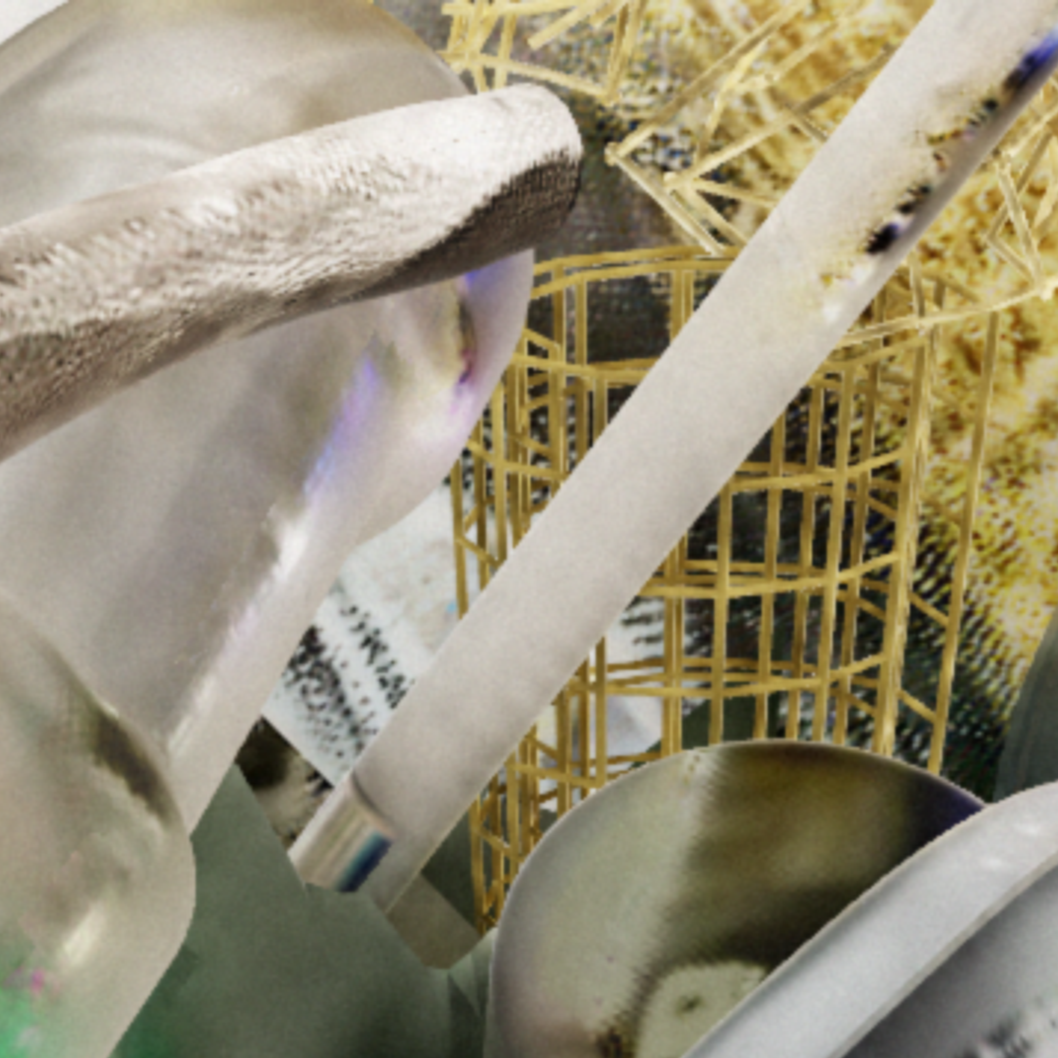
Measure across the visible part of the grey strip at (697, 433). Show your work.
Real size: about 1.7 cm
Edges: (637, 385), (737, 465)
Size in pixels = sqrt((737 - 637)^2 + (465 - 385)^2) = 128 px
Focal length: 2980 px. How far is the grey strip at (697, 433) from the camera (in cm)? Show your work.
Distance = focal length * real size / size in pixels = 2980 * 1.7 / 128 = 39.6 cm
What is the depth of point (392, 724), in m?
0.43
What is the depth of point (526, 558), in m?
0.41
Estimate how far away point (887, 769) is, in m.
0.39
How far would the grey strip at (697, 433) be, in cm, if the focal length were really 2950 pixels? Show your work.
Distance = focal length * real size / size in pixels = 2950 * 1.7 / 128 = 39.2 cm
